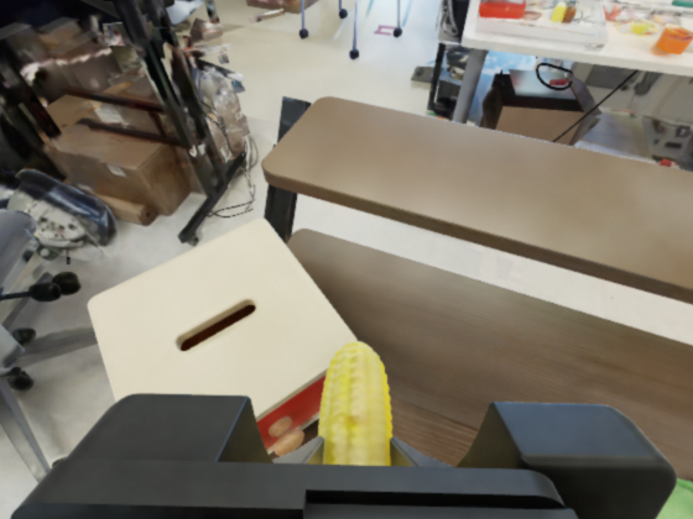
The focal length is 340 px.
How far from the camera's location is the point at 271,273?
0.27 m

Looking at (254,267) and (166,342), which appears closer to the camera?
(166,342)

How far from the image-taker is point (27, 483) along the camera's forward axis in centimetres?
87.4

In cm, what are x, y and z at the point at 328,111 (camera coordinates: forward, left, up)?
(38.2, 1.9, 16.2)

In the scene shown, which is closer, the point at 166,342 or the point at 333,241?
the point at 166,342

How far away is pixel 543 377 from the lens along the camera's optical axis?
32.7cm

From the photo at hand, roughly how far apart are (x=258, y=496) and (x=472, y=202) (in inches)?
11.47

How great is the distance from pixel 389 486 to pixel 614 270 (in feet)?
0.94

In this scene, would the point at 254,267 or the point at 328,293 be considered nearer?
the point at 254,267

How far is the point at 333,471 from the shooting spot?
0.04m

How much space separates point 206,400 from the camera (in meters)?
0.05

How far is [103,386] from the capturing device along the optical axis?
101.9 centimetres

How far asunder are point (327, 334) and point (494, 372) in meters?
0.19

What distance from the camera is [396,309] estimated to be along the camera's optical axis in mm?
375

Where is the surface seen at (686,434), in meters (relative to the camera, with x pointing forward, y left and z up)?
(0.295, -0.303, -0.156)

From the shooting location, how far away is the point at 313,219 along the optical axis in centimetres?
141.4

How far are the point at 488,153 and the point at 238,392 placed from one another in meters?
0.30
